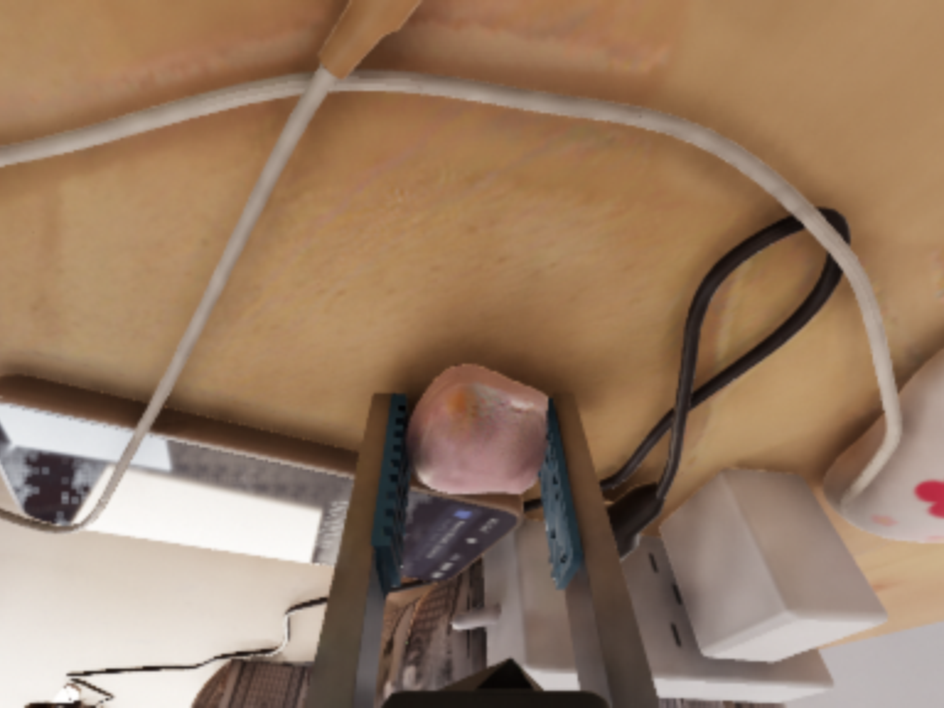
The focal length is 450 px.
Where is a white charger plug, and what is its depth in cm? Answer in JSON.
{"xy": [748, 603], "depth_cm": 13.6}
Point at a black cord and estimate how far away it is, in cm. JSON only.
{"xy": [645, 507], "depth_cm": 15.0}
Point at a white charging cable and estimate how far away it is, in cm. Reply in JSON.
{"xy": [340, 57], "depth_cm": 6.4}
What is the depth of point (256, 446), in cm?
13.2
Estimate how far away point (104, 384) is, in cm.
12.3
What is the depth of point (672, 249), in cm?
9.5
